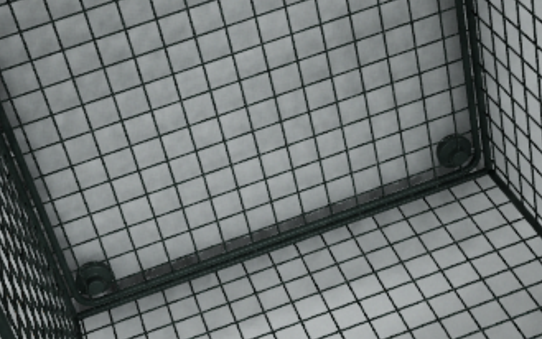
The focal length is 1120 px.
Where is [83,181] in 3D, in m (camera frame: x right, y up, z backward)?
(-0.080, -0.005, -0.475)

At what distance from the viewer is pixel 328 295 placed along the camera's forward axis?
55.1cm

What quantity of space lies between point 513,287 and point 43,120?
266mm

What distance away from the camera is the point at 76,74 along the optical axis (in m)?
0.447

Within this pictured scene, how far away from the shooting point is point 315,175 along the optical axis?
1.669 ft

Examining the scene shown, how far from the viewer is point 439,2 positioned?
46.6cm

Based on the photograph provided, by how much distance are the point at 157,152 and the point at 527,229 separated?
0.200 m

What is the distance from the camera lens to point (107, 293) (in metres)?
0.501

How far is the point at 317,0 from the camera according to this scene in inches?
17.70

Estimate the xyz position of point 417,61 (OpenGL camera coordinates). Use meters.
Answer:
(0.062, 0.046, -0.479)

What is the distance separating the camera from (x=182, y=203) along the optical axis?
0.483m

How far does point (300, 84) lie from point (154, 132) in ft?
0.216

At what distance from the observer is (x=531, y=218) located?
0.491 m

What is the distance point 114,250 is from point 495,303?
0.681ft

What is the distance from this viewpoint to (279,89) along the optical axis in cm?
47.9

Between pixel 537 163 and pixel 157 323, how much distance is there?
19.7 centimetres

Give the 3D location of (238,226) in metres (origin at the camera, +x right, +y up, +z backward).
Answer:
(-0.015, -0.026, -0.512)
